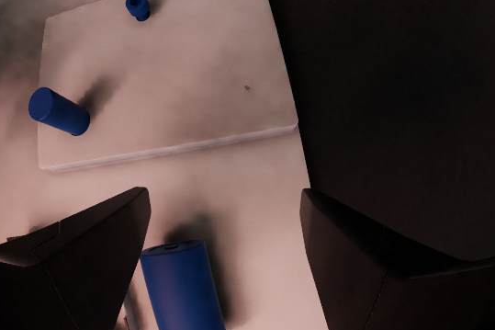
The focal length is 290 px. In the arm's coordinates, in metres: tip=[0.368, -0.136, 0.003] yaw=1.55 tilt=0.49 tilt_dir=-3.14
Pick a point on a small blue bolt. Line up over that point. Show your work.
Small blue bolt: pixel (135, 1)
Going straight down, the gripper lands at: (232, 198)
Gap right in the picture ≈ -0.055 m
Gap up in the picture ≈ 0.108 m
Picture right, in the arm's axes = (cos(yaw), sin(yaw)) = (cos(1.55), sin(1.55)) = (0.021, 1.000)
Picture up, in the arm's axes = (-sin(yaw), cos(yaw)) = (-1.000, 0.021)
Move = gap right × picture right + gap up × picture up = -0.055 × (0.021, 1.000) + 0.108 × (-1.000, 0.021) = (-0.109, -0.053) m
Target = tip + move = (0.368, -0.136) + (-0.109, -0.053) = (0.259, -0.189) m
Distance to move = √((-0.109)² + (-0.053)²) = 0.121 m
Lined up before moving (within 0.02 m)? 0.121 ≥ 0.02, so no
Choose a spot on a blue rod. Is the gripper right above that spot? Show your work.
Blue rod: pixel (59, 109)
Going straight down, the gripper lands at: (232, 198)
Gap right in the picture ≈ -0.079 m
Gap up in the picture ≈ 0.038 m
Picture right, in the arm's axes = (cos(yaw), sin(yaw)) = (cos(1.55), sin(1.55)) = (0.021, 1.000)
Picture up, in the arm's axes = (-sin(yaw), cos(yaw)) = (-1.000, 0.021)
Move = gap right × picture right + gap up × picture up = -0.079 × (0.021, 1.000) + 0.038 × (-1.000, 0.021) = (-0.040, -0.078) m
Target = tip + move = (0.368, -0.136) + (-0.040, -0.078) = (0.328, -0.214) m
Distance to move = √((-0.040)² + (-0.078)²) = 0.088 m
Lined up (within 0.02 m)? 0.088 ≥ 0.02, so no
